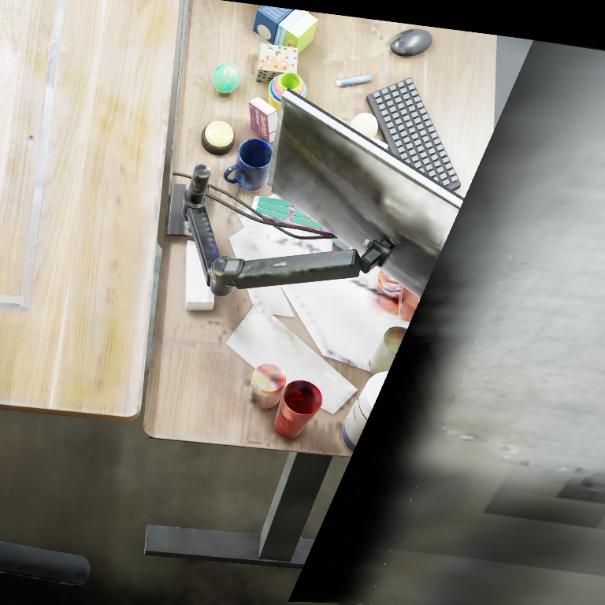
The camera is separated from the surface at x=219, y=554 by 4.24m.
Seen from the camera, the surface at x=64, y=276 lies at a depth of 3.60m.
The distance between the camera and the dark blue mug at x=246, y=178 comes out to 3.81m.
From the lens, the red cup at x=296, y=392 is about 3.52m away.
The range from the camera to the surface at x=72, y=224 is 3.67m.
